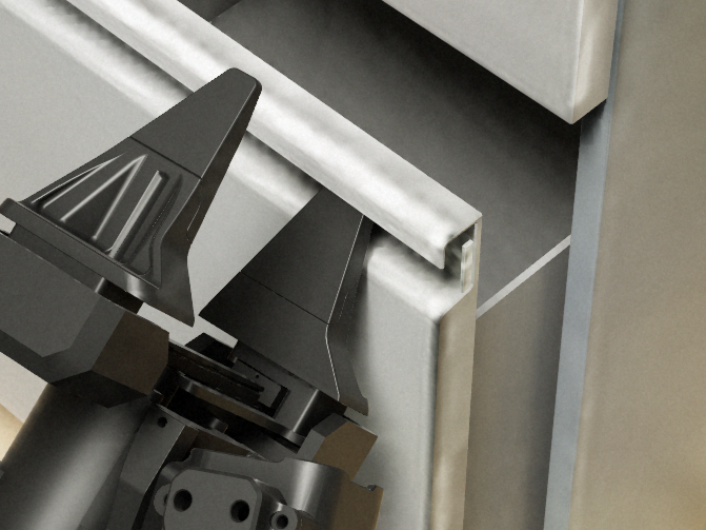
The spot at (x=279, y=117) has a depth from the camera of 82 cm.
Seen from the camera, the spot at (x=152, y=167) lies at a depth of 73 cm.
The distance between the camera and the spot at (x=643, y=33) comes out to 81 cm.
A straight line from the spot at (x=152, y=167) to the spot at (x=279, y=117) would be 10 cm long.
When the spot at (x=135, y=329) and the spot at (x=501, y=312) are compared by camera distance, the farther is the spot at (x=501, y=312).
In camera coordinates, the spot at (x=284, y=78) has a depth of 83 cm.
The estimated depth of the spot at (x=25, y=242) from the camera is 71 cm.
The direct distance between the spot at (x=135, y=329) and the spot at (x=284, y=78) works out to 17 cm.
